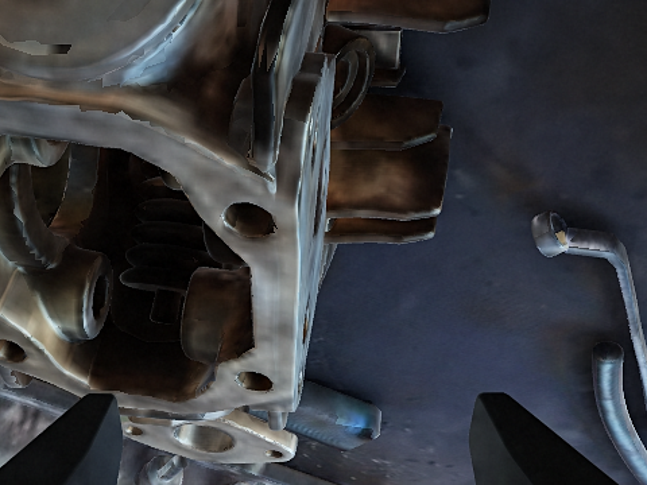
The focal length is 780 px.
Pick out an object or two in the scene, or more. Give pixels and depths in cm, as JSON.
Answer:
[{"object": "offset wrench", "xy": [554, 236], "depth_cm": 22.8}]

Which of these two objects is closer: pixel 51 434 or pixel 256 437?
pixel 51 434

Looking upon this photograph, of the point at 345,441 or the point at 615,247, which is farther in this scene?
the point at 345,441

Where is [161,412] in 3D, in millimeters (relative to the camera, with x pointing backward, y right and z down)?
(-166, -35, 36)

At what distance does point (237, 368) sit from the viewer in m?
0.145

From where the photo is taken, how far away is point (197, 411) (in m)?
0.159

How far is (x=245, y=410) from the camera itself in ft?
0.850

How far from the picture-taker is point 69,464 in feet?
0.291

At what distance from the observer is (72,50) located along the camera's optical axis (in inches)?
3.81

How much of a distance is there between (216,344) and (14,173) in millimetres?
49

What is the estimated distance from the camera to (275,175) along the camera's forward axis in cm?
10.8

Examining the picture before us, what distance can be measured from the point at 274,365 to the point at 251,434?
0.382 ft

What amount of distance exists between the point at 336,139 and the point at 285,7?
88 millimetres

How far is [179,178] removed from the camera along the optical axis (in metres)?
0.108

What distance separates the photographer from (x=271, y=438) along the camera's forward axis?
0.253 m

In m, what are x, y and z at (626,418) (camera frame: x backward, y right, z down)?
(-0.311, 0.118, 0.069)

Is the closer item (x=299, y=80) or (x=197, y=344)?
(x=299, y=80)

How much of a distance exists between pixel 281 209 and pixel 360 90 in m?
0.079
